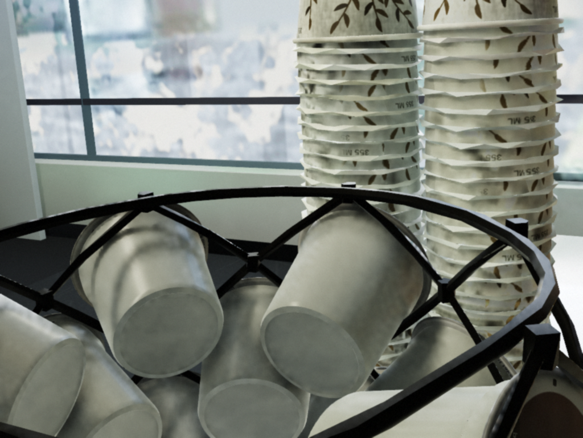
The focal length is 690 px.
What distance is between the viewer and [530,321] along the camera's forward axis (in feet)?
0.387

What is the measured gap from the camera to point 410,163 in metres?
0.470

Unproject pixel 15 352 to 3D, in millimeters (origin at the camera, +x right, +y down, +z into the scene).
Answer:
(-69, 33, 172)

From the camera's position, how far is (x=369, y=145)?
0.453 meters

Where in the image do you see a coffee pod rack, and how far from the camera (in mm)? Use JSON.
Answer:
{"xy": [435, 382], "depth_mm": 101}

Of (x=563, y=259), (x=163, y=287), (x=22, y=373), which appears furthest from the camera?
(x=563, y=259)

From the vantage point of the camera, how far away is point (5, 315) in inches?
7.13

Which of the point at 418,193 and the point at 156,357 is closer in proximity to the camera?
the point at 156,357

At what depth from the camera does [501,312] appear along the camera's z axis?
445 mm

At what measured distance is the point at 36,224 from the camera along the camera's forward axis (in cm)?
20.4

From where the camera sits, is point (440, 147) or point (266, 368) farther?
point (440, 147)

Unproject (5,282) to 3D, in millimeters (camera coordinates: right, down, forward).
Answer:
(-85, 19, 207)

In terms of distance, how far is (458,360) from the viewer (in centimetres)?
10.6

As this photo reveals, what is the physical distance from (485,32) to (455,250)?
5.40 inches

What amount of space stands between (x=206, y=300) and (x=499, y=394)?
119 mm

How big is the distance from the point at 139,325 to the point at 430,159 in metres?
0.286

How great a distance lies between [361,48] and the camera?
1.424 ft

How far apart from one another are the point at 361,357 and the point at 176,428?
0.263 ft
